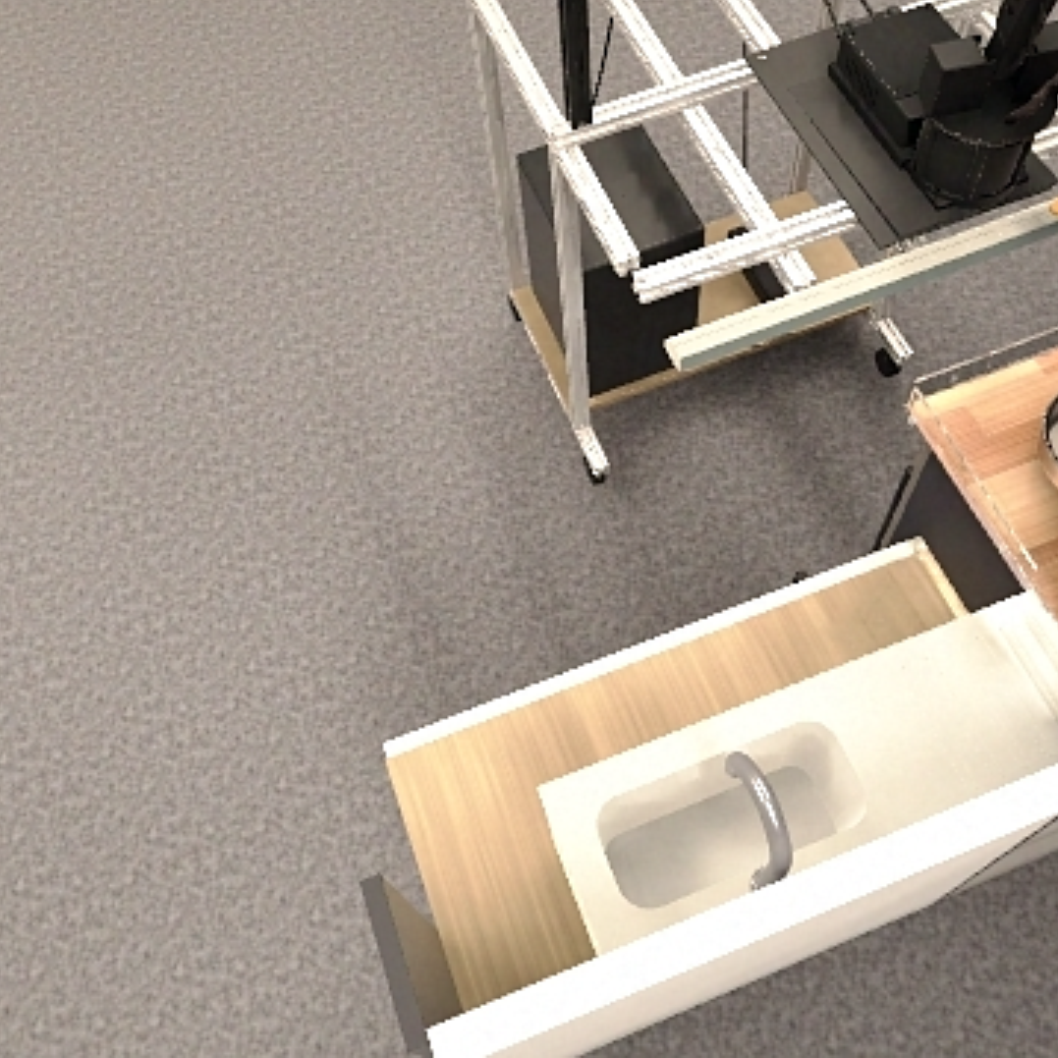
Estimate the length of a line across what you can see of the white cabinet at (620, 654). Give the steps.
Physical span ~ 45.4 cm
Edges: (383, 747), (904, 544)
Span in pixels = sqrt((904 - 383)**2 + (747 - 544)**2) = 559 px
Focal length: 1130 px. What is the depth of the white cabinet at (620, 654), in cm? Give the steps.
Distance from the camera = focal length * physical span / span in pixels = 1130 * 45.4 / 559 = 91.8 cm
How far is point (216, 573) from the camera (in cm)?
151.0
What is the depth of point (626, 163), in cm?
134.9
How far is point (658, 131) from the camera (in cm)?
185.4
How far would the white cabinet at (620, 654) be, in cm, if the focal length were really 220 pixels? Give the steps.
Distance from the camera = focal length * physical span / span in pixels = 220 * 45.4 / 559 = 17.9 cm
